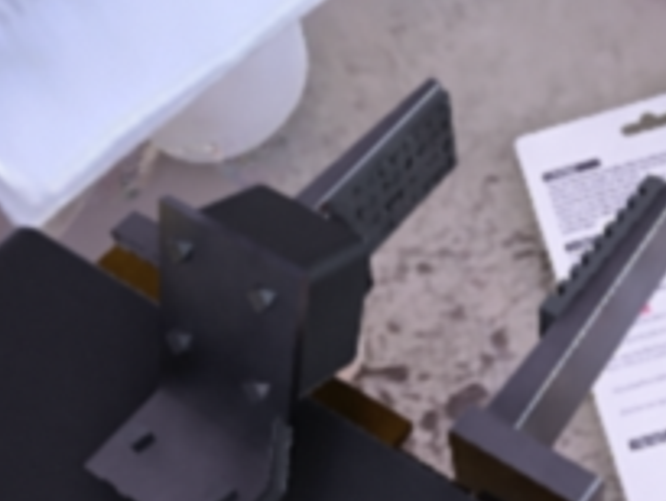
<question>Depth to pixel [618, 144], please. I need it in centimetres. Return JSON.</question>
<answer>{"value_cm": 53.8}</answer>
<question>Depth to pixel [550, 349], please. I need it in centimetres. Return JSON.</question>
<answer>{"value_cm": 17.9}</answer>
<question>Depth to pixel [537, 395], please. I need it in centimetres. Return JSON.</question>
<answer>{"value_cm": 17.4}</answer>
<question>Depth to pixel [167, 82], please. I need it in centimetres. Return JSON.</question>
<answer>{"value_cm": 44.9}</answer>
